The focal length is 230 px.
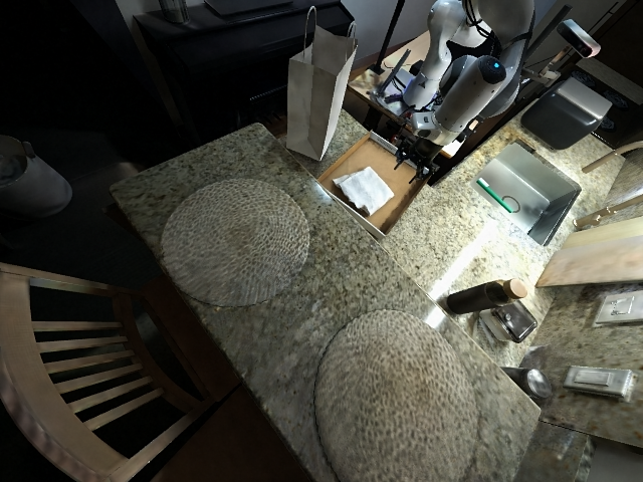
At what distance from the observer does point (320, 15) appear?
1637 mm

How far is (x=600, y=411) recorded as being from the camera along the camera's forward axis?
0.49m

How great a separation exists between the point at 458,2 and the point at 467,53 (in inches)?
24.06

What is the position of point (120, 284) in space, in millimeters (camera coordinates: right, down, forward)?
(-1221, 265, 1401)

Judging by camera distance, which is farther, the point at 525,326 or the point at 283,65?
the point at 283,65

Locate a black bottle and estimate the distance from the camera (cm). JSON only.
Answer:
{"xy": [473, 296], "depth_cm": 67.2}

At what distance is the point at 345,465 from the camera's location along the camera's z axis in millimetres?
464

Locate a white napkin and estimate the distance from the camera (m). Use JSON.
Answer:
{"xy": [361, 188], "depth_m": 0.880}

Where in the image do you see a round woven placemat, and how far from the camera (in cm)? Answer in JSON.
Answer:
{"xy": [408, 375], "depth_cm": 55.4}

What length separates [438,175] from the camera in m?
2.26

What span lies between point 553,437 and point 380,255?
54.8cm

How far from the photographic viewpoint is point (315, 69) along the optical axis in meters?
0.65

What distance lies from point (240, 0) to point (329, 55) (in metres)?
1.17

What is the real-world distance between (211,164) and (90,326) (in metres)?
0.52

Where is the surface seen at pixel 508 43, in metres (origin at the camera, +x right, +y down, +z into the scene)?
(0.470, -0.496, 0.580)

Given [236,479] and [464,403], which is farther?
[236,479]

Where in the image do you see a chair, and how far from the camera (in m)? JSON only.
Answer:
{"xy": [22, 350], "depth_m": 0.406}

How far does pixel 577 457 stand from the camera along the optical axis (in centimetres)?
45.8

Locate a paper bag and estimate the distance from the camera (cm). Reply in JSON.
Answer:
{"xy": [332, 66], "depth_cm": 81.9}

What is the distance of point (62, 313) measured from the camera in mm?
1293

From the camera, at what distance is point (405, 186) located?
3.152ft

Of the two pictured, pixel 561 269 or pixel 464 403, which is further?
pixel 561 269
